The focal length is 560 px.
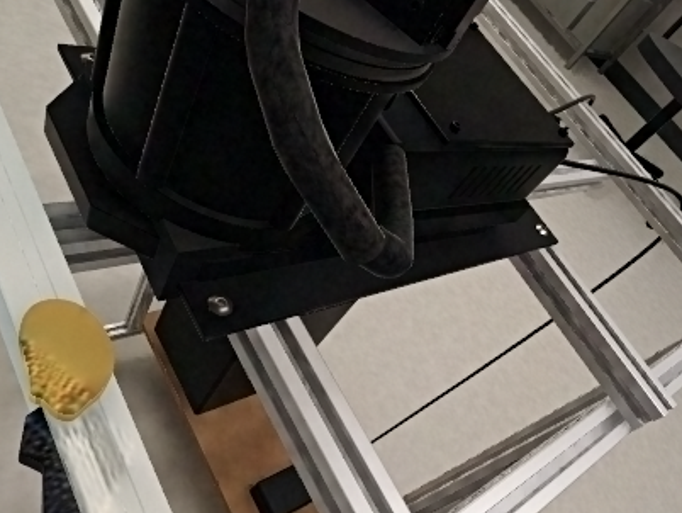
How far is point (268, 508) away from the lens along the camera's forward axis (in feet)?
2.461

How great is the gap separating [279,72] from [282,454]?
810 mm

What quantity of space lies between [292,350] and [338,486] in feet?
0.171

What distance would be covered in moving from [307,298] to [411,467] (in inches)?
36.76

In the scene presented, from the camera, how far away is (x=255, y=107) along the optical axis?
0.500 feet

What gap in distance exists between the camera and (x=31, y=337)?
15.3cm

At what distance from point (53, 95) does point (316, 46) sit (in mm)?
1257

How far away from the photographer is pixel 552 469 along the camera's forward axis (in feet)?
0.840

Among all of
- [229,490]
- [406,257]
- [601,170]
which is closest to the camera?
[406,257]

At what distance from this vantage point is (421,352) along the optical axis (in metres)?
1.251

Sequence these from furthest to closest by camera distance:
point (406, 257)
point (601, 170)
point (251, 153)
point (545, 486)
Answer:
point (601, 170) > point (545, 486) > point (251, 153) > point (406, 257)

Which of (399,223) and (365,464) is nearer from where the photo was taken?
(399,223)

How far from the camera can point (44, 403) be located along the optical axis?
145 mm

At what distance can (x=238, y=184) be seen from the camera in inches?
6.74

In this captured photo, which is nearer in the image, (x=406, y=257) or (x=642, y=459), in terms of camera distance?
(x=406, y=257)

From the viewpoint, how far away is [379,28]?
14.2 cm

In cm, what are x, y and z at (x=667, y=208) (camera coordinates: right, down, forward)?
(27.2, -3.9, 46.4)

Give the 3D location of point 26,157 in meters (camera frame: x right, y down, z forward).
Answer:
(-0.587, -0.181, 1.084)

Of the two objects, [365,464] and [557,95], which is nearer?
[365,464]

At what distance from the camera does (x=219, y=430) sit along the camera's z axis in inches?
32.48

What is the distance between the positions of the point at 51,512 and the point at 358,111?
0.424ft

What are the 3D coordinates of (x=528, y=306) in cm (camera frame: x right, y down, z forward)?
(53.0, 14.4, 156.0)

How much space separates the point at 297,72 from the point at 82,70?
0.488 ft
